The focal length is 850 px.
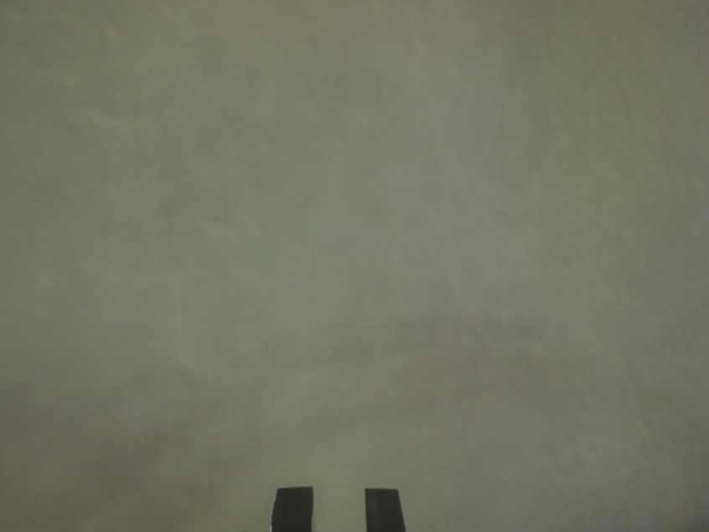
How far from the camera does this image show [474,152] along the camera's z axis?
11.13 inches

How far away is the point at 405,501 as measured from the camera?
10.68 inches

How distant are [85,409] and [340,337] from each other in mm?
78

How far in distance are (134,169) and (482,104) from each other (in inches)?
4.83

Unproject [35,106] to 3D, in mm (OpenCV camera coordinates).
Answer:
(-77, -38, 203)

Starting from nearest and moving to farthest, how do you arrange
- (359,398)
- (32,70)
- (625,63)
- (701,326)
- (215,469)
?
(32,70), (215,469), (359,398), (625,63), (701,326)

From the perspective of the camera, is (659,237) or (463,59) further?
(659,237)

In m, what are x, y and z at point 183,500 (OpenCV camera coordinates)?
(-0.046, 0.064, 0.228)

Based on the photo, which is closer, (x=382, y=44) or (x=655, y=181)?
(x=382, y=44)

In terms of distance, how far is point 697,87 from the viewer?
1.144 ft

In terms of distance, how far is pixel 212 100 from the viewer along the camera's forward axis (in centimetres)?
22.9

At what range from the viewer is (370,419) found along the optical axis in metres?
0.262

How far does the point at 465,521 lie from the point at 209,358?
4.42 inches

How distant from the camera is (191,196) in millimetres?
227

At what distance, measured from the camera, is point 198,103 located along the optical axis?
8.93 inches

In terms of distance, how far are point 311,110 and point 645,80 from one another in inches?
5.98

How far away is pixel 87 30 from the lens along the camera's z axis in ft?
0.688

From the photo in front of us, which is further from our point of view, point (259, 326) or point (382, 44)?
point (382, 44)

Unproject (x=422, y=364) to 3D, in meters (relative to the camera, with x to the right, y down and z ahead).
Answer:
(0.022, 0.032, 0.273)

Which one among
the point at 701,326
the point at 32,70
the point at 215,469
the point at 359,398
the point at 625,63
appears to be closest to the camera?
the point at 32,70

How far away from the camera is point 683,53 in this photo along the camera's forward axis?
0.343 m

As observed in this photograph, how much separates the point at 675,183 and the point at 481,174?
10.3cm

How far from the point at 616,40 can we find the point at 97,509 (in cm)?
24.3
